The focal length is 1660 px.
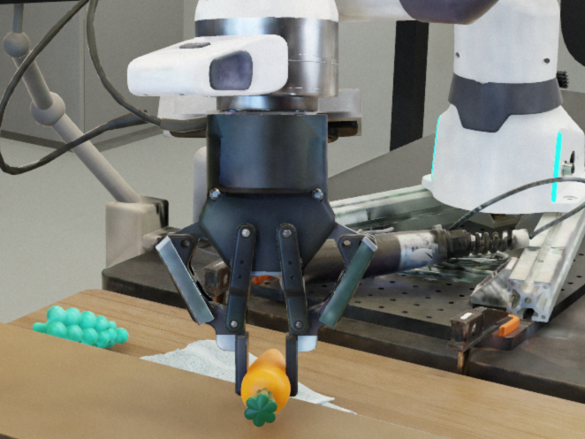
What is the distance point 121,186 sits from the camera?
1.803 metres

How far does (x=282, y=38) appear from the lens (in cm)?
97.4

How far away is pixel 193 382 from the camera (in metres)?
1.102

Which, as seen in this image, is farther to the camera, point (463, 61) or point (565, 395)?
point (463, 61)

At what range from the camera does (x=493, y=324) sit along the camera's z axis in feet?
4.992

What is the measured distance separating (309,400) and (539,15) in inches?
22.01

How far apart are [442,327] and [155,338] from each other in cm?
26.8

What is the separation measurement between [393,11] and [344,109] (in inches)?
2.79

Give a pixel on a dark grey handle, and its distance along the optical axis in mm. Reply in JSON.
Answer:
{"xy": [389, 261], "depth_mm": 1621}

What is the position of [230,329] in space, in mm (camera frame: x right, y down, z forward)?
(-38, 67, 1018)

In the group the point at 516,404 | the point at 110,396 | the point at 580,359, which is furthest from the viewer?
the point at 580,359

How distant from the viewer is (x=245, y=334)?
3.365ft

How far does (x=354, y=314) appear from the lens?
1.597m

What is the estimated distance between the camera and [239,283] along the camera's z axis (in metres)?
1.012

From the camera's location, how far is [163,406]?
1.064 metres

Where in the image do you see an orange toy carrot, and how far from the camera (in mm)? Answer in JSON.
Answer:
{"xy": [266, 401], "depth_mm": 975}

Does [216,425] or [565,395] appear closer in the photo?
[216,425]

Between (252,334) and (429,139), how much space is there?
0.835 metres

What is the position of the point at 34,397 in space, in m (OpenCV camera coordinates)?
(-0.167, 0.115, 1.075)
